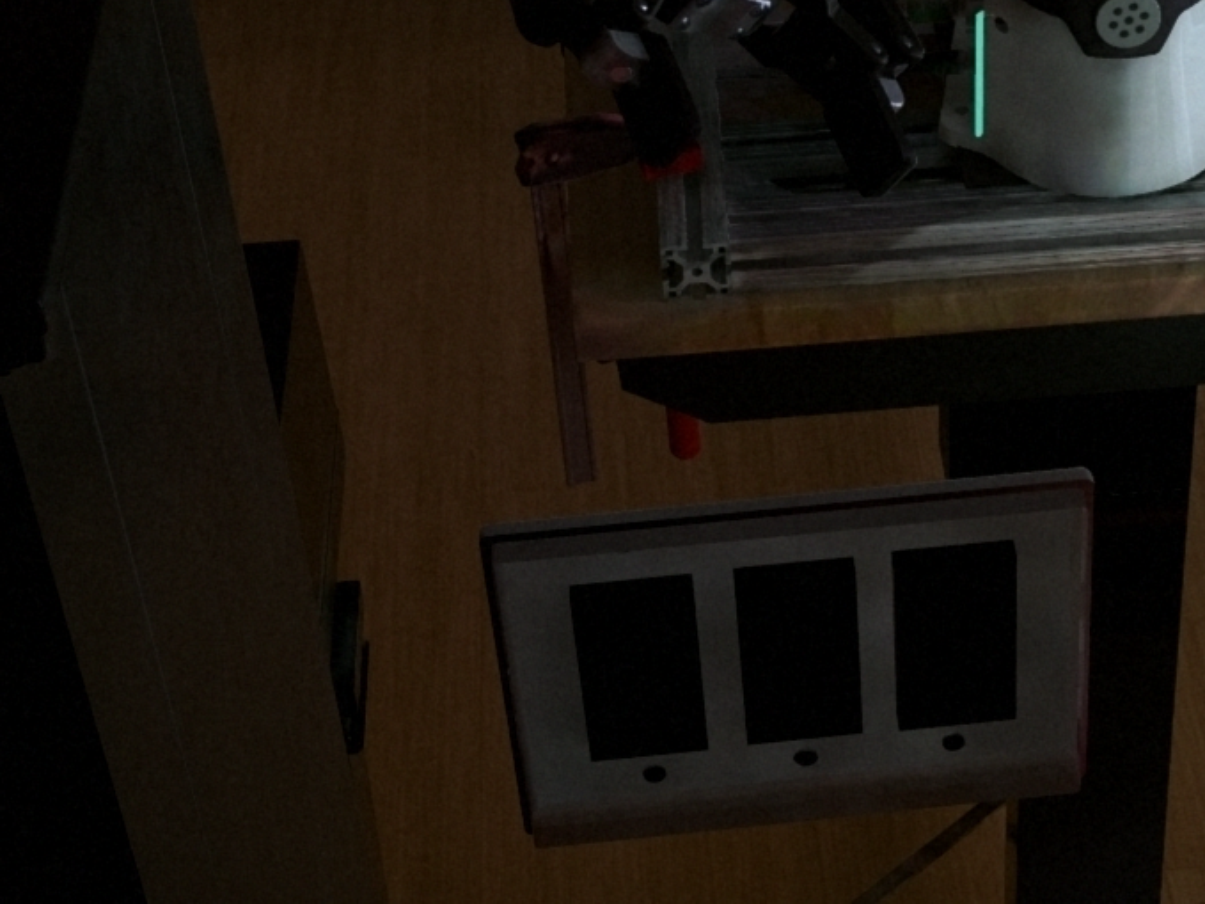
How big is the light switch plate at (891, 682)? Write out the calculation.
Physical span ~ 17.2 cm
Edges: (502, 687), (1089, 631)
Span in the image = sqrt((1089 - 502)**2 + (687 - 631)**2) = 590 px
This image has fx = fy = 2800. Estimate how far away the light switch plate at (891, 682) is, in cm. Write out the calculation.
Distance from the camera = focal length * physical span / span in the image = 2800 * 17.2 / 590 = 81.6 cm
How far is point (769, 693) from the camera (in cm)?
81.4
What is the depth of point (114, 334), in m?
0.91
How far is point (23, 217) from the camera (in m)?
0.76
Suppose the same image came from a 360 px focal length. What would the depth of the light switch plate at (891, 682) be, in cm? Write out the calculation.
Distance from the camera = focal length * physical span / span in the image = 360 * 17.2 / 590 = 10.5 cm
